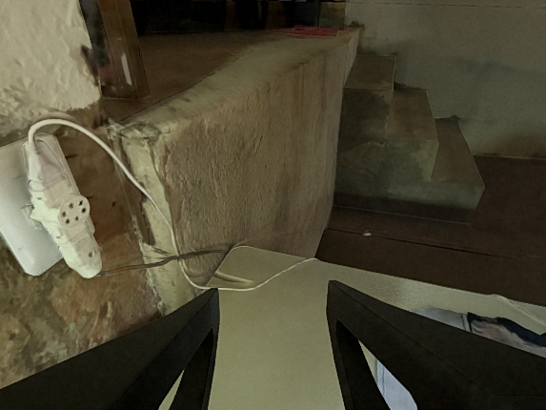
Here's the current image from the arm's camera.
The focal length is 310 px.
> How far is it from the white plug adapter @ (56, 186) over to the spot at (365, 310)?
29.2 centimeters
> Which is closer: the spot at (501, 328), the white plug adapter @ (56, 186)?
The white plug adapter @ (56, 186)
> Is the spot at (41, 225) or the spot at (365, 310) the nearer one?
The spot at (365, 310)
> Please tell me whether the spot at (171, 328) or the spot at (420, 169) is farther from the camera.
The spot at (420, 169)
